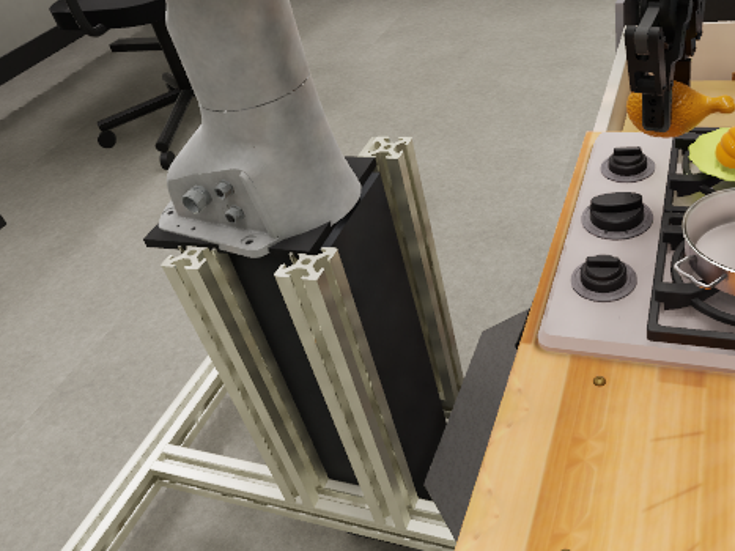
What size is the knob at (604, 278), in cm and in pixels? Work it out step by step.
Real size ≈ 5.2 cm
Edge pixels: (571, 278), (637, 278)
Apparent size = 637 − 571 = 66 px
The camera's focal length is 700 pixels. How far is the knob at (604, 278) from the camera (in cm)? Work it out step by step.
Depth = focal length × real size ÷ apparent size = 700 × 5.2 ÷ 66 = 55.2 cm
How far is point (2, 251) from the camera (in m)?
1.939
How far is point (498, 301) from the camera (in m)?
1.433
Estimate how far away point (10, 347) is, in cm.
159.2
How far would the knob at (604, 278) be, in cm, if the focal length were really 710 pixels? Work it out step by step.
Depth = focal length × real size ÷ apparent size = 710 × 5.2 ÷ 66 = 55.9 cm
